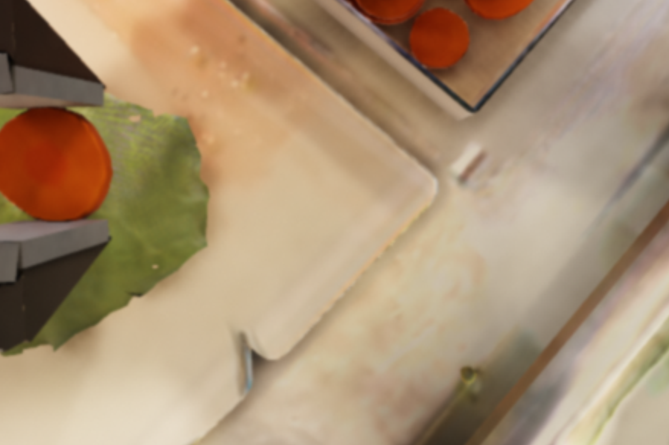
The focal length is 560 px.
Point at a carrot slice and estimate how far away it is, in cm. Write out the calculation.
Position in the image: (25, 154)
Opposite edges: (51, 106), (51, 222)
Size in the image = 222 − 106 = 116 px
True size ≈ 3.2 cm
Depth = focal length × true size ÷ size in the image = 560 × 3.2 ÷ 116 = 15.4 cm
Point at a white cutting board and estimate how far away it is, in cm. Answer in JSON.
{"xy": [198, 336], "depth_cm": 20.8}
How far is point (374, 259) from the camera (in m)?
0.20
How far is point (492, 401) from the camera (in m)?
0.20
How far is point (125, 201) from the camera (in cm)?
20.7
